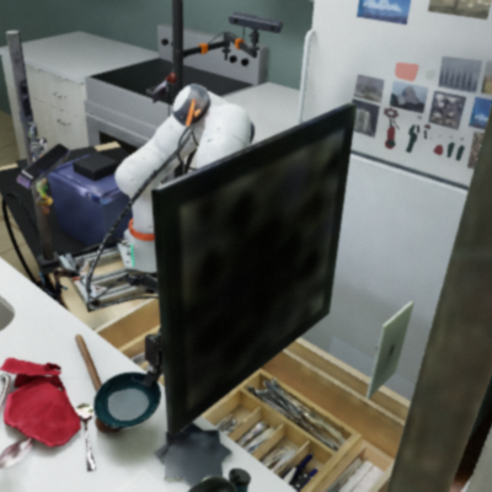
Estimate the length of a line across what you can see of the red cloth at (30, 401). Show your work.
Real size ≈ 12.8 cm
Opposite edges: (5, 404), (68, 399)
Size in the image = √((68 - 5)² + (404 - 399)²) = 63 px
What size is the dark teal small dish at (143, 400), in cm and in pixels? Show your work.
Real size ≈ 13.0 cm
Opposite edges: (93, 399), (160, 399)
Size in the image = 160 - 93 = 67 px
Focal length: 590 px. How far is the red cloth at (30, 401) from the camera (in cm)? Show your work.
Depth = focal length · real size / size in the image = 590 · 12.8 / 63 = 119.9 cm
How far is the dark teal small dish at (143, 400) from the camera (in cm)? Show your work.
Depth = focal length · real size / size in the image = 590 · 13.0 / 67 = 114.5 cm
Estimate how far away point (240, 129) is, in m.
1.298
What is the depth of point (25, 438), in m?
1.119
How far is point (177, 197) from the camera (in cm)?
34.2
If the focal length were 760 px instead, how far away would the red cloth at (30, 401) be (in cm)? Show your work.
Depth = focal length · real size / size in the image = 760 · 12.8 / 63 = 154.4 cm
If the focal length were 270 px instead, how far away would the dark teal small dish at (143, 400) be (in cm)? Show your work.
Depth = focal length · real size / size in the image = 270 · 13.0 / 67 = 52.4 cm
